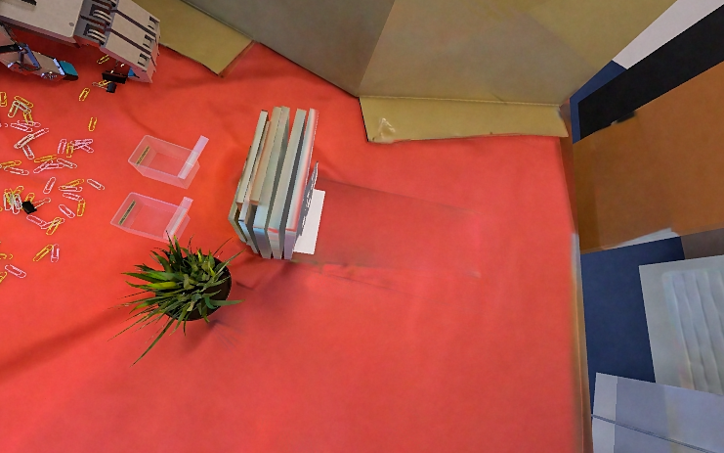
the clear plastic box at (135,210) camera range: 0.554m
distance camera to the green grass plant at (192,279): 0.470m
depth to pixel (374,116): 0.719m
nearer item, pixel (326,69) vs pixel (665,212): pixel (326,69)
distance from the book at (272,134) to the clear plastic box at (135,210): 0.295m
